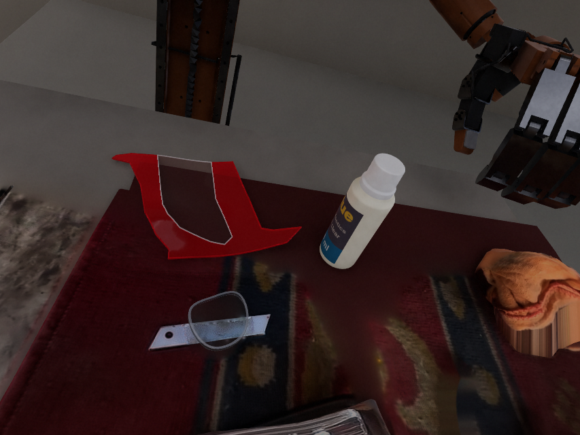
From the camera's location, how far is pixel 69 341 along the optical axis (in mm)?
283

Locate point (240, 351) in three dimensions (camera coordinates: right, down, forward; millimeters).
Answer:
(-43, 117, 313)

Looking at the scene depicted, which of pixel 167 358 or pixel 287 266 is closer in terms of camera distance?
pixel 167 358

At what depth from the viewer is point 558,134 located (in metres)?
0.359

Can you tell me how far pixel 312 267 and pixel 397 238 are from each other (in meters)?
0.144

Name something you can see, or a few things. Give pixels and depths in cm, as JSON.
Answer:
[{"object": "silver cutter blade", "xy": [165, 335], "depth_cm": 30.3}, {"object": "red plastic cover", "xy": [226, 225], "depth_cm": 40.3}, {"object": "crumpled orange cloth", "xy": [532, 321], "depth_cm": 38.6}, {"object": "white glue bottle", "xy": [343, 238], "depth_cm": 37.1}]

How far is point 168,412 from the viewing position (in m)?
0.267

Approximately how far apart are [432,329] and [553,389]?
0.144 meters

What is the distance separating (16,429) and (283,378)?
184mm

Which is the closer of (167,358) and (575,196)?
(167,358)

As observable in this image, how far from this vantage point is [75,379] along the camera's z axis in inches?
10.49

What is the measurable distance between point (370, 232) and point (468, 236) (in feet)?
0.812

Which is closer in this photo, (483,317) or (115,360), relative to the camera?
(115,360)

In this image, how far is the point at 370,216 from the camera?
0.340 metres

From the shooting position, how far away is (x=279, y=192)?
1.546 feet

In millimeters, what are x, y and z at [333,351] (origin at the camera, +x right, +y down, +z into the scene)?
(42, 127, 336)

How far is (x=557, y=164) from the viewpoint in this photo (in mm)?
375

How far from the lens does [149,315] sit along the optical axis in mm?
313
